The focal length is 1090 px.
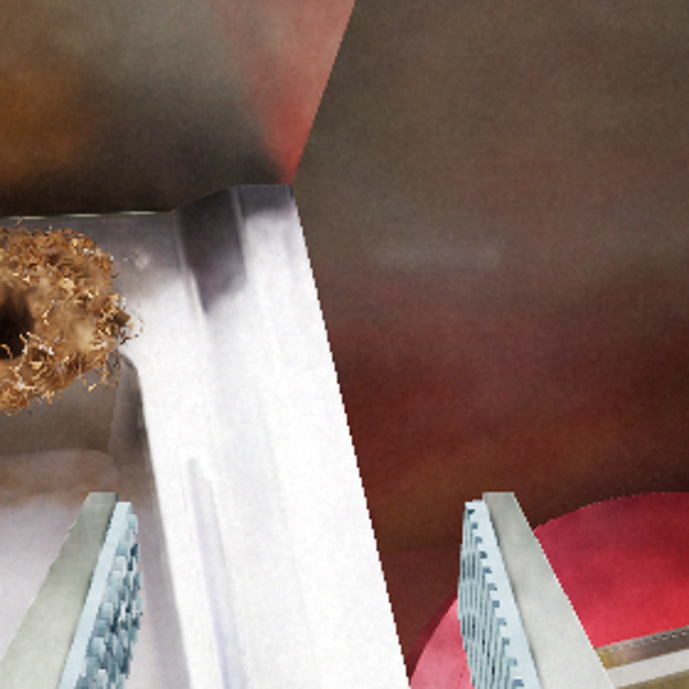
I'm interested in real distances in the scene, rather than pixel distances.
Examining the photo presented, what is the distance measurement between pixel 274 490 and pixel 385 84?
0.663 ft

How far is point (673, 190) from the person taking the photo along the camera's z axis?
658mm

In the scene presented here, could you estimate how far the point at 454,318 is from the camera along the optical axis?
0.748 m

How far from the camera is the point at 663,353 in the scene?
0.893 meters

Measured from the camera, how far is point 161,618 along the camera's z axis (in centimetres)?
44.0

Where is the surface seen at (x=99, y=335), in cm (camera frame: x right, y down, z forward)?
(-9.3, -0.3, 41.1)

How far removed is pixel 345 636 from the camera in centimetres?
39.3

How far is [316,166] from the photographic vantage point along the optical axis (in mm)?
555

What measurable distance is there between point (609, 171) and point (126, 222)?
0.287m

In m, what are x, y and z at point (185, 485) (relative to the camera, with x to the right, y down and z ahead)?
(-0.061, 0.055, 0.416)

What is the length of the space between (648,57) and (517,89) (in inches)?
2.48

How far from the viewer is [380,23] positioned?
47.5 cm

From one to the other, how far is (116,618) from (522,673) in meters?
0.059

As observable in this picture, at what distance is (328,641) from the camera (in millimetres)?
391

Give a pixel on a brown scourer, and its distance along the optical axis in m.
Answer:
[38, 286], 0.412 m
